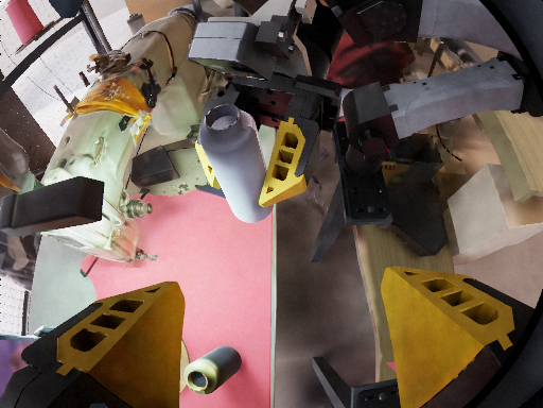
Input: Say which is more distant from the camera: the black rectangular box at (56, 207) or the dark thread spool at (198, 372).
Output: The dark thread spool is further.
Input: Guess how far the open necked cylinder at (241, 170) is from the lens. [m]
Output: The depth is 0.143 m.
Input: Give me the direct distance from the dark thread spool at (198, 372) to the open necked cylinder at (241, 170). [m]
Output: Close to 0.189 m.
Input: How far back from the lens is point (194, 24) in m?
Output: It's roughly 0.384 m from the lens.
Input: Estimate the distance between the camera and point (199, 374). [m]
Output: Roughly 0.179 m.
